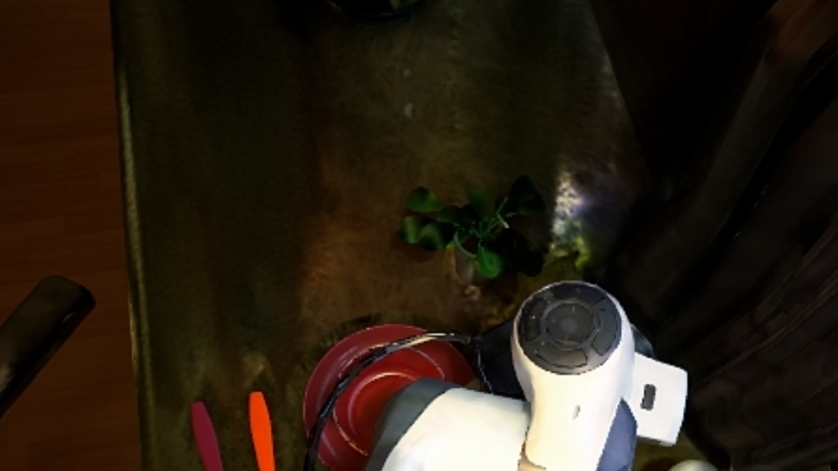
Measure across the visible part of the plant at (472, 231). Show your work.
True size ≈ 12.8 cm
Edges: (397, 231), (517, 231)
Size in pixels = 517 - 397 = 120 px
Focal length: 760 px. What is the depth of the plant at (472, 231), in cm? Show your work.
Distance = focal length · true size / size in pixels = 760 · 12.8 / 120 = 81.1 cm
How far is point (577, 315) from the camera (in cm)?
49.6
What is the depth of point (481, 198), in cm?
81.3
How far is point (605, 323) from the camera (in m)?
0.492
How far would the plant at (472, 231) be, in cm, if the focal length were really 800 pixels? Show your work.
Distance = focal length · true size / size in pixels = 800 · 12.8 / 120 = 85.3 cm
